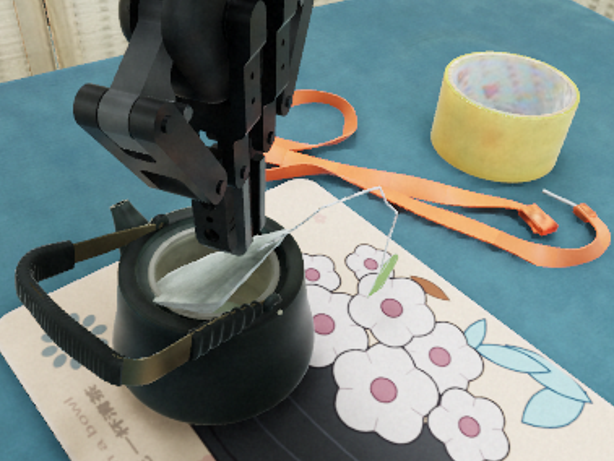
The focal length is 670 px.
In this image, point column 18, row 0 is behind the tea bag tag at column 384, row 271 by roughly 43.7 cm.
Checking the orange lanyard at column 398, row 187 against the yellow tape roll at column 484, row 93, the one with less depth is the orange lanyard.
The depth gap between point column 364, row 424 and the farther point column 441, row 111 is 15.6 cm.
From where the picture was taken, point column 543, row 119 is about 41.7 cm away.
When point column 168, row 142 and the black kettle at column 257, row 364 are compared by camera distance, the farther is the black kettle at column 257, row 364.
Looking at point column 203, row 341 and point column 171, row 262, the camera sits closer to point column 203, row 341.
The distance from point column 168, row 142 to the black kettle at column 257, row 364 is 12.8 cm.
